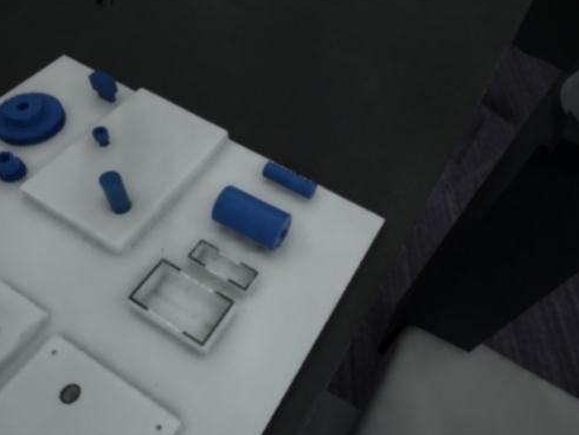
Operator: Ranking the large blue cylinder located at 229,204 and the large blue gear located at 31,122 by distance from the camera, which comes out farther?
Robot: the large blue gear
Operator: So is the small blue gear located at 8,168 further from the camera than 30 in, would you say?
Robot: no
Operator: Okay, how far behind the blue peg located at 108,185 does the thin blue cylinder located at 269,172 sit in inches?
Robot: 2.6 in
